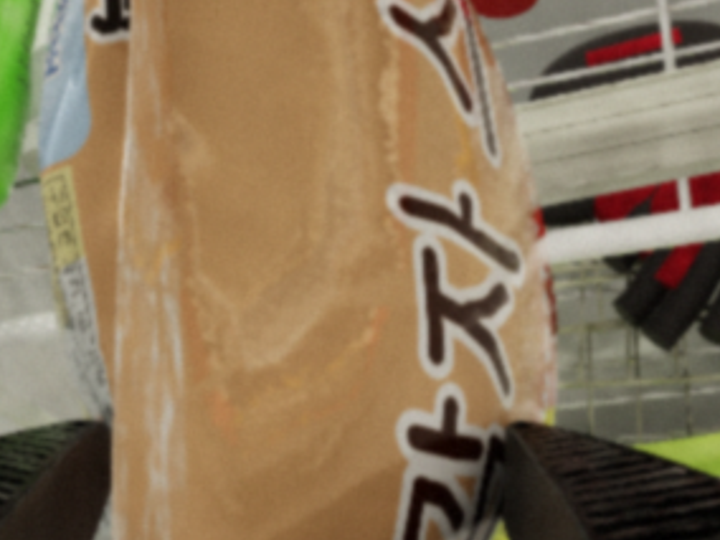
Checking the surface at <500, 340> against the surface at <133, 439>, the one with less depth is the surface at <133, 439>.
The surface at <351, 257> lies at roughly 16.5 centimetres from the camera.
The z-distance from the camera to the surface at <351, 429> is 15.6 centimetres.
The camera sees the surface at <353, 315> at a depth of 16.1 centimetres.
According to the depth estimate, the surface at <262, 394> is 14.9 centimetres from the camera.
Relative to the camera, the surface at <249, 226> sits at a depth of 15.8 centimetres.
